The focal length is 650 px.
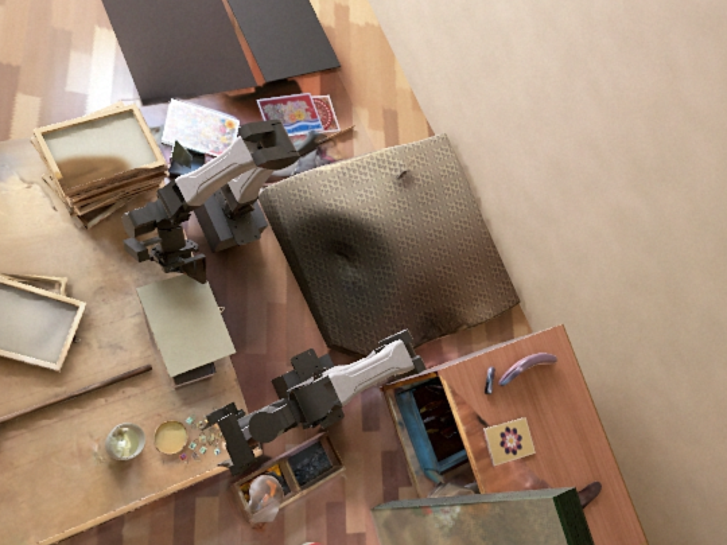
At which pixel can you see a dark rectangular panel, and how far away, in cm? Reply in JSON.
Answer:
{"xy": [163, 28], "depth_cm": 190.7}

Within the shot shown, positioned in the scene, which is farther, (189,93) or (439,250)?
(439,250)

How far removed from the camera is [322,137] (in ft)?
6.633

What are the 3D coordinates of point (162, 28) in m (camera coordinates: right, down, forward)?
(-0.587, -0.712, 1.905)

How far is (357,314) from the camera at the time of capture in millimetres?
1842

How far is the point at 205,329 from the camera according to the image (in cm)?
153.5

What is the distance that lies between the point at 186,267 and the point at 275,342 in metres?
0.378

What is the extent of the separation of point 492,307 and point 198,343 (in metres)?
0.962

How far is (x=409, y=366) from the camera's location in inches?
50.90

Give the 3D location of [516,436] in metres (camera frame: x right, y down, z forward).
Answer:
(0.380, 0.407, 1.595)

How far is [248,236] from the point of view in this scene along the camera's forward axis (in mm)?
1707

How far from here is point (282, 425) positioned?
1134mm

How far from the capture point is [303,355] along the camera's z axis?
1676 mm

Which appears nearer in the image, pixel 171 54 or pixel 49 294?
pixel 49 294

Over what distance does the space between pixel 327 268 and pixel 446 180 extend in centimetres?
52.5

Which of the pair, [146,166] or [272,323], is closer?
[146,166]

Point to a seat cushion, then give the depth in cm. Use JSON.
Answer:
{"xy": [409, 238], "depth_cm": 197.6}

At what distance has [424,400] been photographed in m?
1.873

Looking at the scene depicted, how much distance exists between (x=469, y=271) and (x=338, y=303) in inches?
18.61
